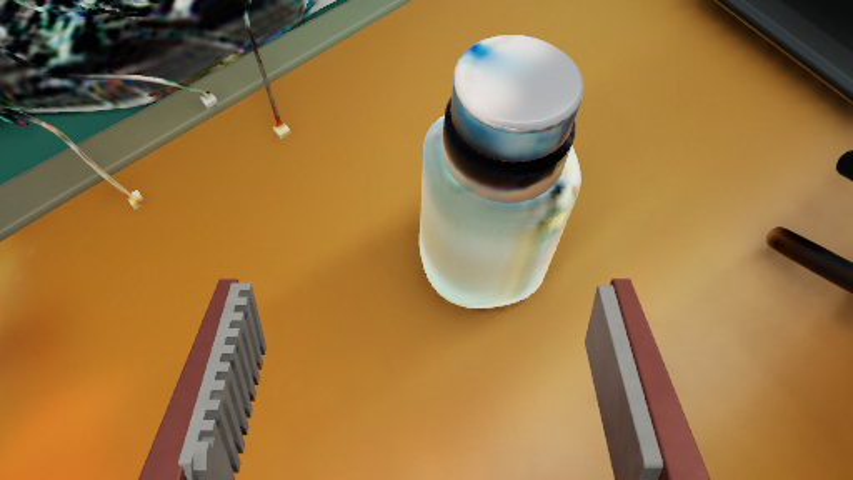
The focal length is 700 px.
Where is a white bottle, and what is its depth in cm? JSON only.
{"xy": [498, 202], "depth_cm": 25.1}
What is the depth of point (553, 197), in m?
0.254
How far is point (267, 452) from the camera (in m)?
0.284
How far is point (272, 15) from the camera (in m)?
0.408
